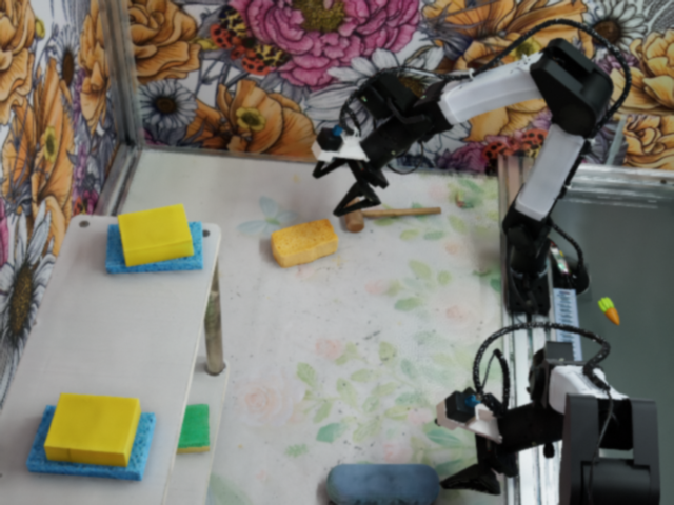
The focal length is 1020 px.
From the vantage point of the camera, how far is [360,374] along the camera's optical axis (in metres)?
1.62

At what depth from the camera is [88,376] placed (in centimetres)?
117.0

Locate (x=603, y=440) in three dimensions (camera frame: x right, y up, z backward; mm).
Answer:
(282, -199, -1083)

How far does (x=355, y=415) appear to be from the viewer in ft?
5.13

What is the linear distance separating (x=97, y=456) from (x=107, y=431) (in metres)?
0.03

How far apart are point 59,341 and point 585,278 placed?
3.256 feet

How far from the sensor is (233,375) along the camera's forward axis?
161.2 cm

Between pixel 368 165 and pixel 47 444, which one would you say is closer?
pixel 47 444

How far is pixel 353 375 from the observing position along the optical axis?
5.312ft

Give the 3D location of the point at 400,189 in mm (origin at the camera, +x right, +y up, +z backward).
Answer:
(120, 118, -1930)

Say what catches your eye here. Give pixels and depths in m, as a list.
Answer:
- wooden mallet (353, 218): 1.824 m
- yellow rectangular block (76, 413): 1.084 m
- orange cleaning sponge (322, 239): 1.783 m
- blue cleaning sponge (184, 263): 1.281 m

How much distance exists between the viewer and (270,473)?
1.49 m

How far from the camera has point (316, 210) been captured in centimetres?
188.2

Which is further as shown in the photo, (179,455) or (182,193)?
(182,193)

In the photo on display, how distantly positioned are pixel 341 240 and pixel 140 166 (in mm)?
427

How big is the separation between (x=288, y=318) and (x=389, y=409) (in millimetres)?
243

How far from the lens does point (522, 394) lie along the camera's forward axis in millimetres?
1601

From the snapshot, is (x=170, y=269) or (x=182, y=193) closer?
(x=170, y=269)
